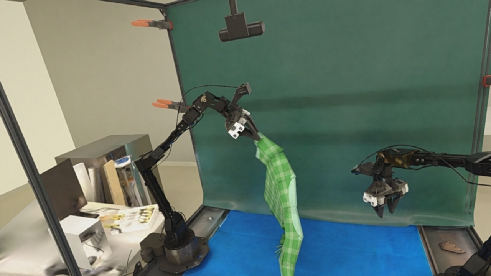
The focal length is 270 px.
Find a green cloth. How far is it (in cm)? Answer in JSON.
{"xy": [282, 198], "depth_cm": 84.8}
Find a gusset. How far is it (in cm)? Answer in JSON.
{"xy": [456, 249], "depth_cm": 92.8}
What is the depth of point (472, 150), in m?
0.939
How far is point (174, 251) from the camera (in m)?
1.000
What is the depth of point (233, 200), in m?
1.377
